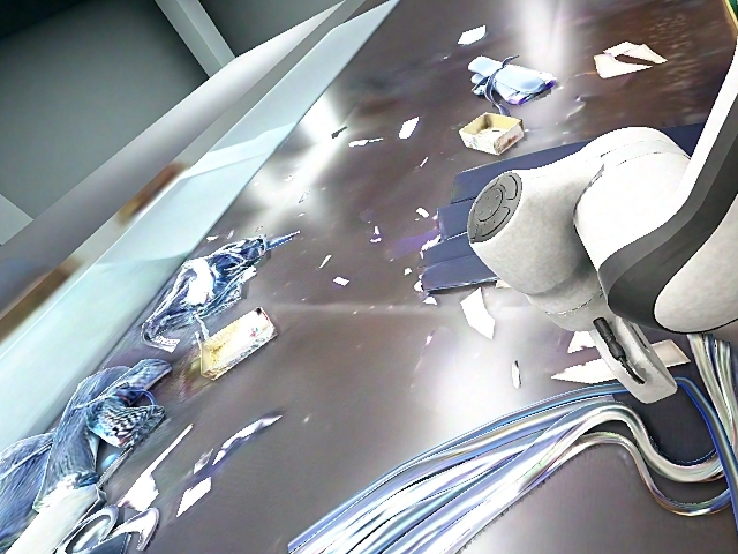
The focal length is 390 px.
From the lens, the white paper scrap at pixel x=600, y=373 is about 52.1 cm away.
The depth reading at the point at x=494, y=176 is 91.3 cm.
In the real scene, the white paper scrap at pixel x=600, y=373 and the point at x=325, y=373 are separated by 46.2 cm, point to point.
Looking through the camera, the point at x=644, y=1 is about 120.0 cm away.
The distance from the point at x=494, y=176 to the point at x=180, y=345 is 91.5 cm.
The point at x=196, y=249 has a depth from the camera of 147.2 cm.
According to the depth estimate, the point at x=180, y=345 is 106.5 cm from the camera.
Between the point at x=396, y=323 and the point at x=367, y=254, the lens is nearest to the point at x=396, y=323.
